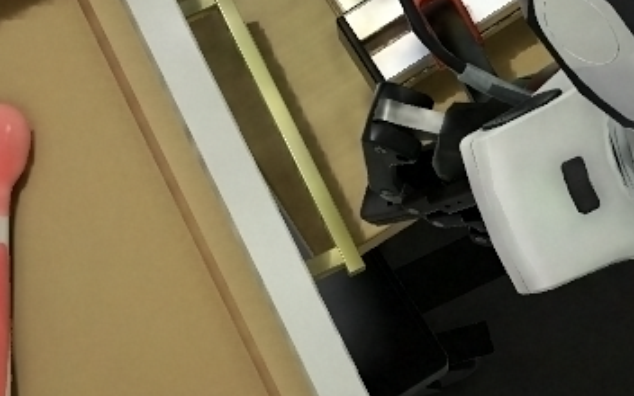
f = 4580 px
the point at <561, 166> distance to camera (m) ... 1.70
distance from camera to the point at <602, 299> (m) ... 2.78
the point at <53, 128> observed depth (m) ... 2.08
